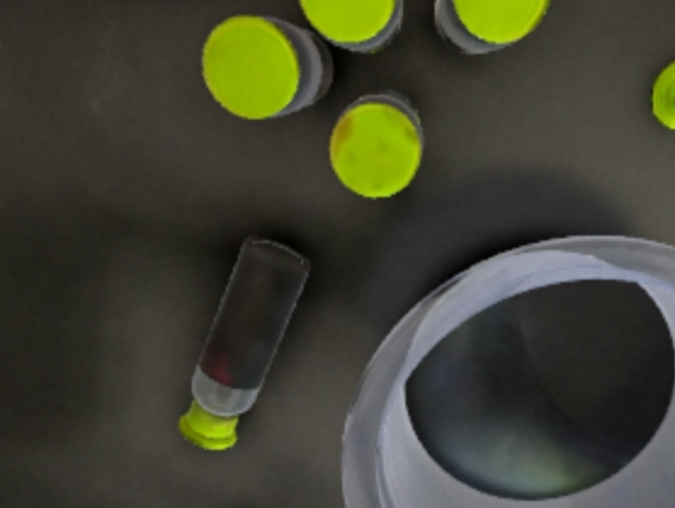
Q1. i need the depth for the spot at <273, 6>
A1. About 18.6 centimeters.

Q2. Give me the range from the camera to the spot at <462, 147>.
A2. About 18.9 centimeters.

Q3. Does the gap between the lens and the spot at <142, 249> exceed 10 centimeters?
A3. Yep.

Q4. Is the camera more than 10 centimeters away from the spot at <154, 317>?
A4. Yep.

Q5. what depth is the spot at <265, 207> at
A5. About 19.8 centimeters.

